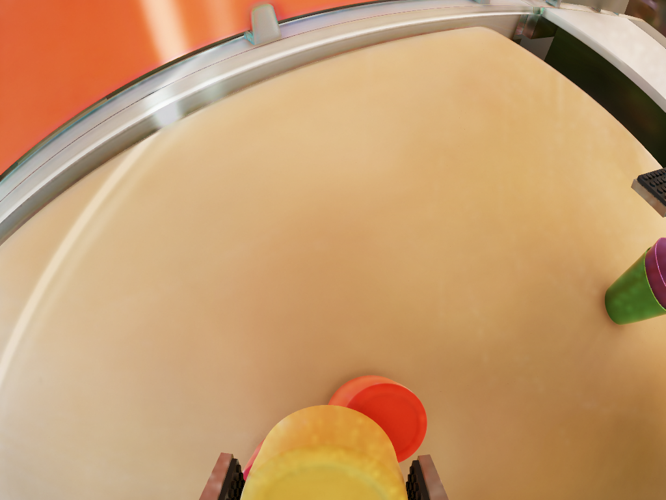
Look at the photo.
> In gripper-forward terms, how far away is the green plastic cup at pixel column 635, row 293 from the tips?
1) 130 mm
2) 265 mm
1
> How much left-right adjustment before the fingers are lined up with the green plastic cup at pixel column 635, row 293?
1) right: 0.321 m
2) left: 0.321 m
1
